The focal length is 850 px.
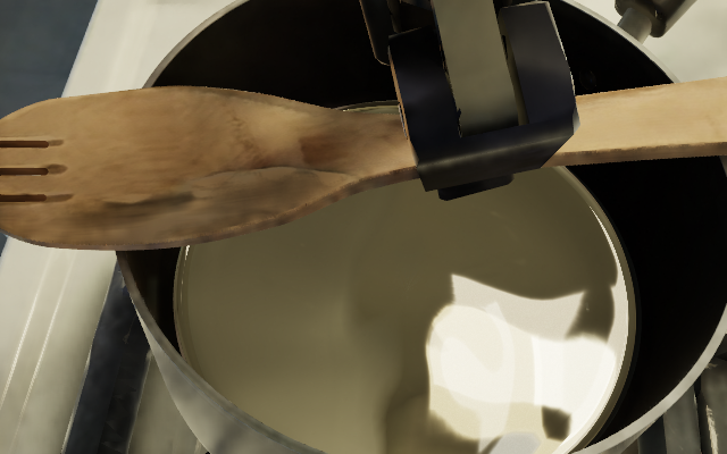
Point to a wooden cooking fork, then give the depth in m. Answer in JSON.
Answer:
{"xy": [245, 181], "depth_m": 0.235}

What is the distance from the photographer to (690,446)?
12.34 inches

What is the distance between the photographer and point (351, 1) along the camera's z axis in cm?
30.8

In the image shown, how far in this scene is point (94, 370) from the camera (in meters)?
0.319

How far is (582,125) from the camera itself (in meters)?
0.249

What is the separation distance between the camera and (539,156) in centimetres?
15.7

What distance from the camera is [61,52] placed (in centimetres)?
164.5

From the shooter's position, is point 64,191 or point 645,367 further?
point 645,367

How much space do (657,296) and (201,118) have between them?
0.562 ft

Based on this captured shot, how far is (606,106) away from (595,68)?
0.055 metres

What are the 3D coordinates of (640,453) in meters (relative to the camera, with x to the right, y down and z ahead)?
(0.106, 0.087, 0.325)

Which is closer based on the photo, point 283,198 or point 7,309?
point 283,198

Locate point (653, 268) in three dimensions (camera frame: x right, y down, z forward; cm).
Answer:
(10.5, 1.5, 30.7)

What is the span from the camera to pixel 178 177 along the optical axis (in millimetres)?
236

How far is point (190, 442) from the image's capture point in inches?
13.52

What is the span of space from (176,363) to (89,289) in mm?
151

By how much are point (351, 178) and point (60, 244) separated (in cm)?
7.9

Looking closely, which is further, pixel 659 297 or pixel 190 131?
pixel 659 297
